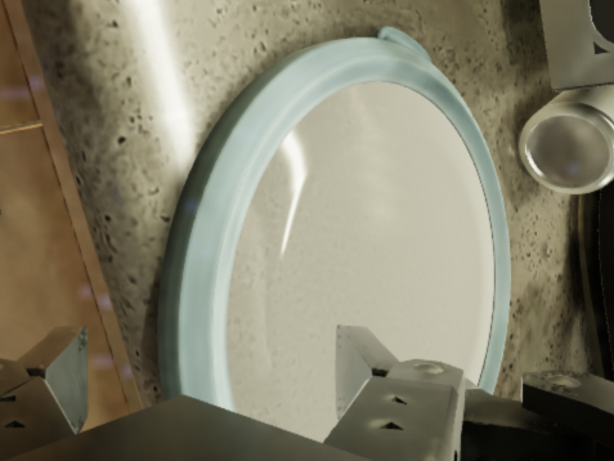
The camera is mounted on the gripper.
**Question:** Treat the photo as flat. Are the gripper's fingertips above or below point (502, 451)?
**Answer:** Above.

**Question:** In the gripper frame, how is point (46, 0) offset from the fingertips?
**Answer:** Left 51 millimetres, up 101 millimetres, forward 44 millimetres.

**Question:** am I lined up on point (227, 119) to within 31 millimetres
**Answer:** No.

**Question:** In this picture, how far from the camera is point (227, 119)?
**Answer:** 219 millimetres.

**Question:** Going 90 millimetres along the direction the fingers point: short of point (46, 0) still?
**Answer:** No.

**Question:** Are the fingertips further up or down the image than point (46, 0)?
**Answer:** Down.

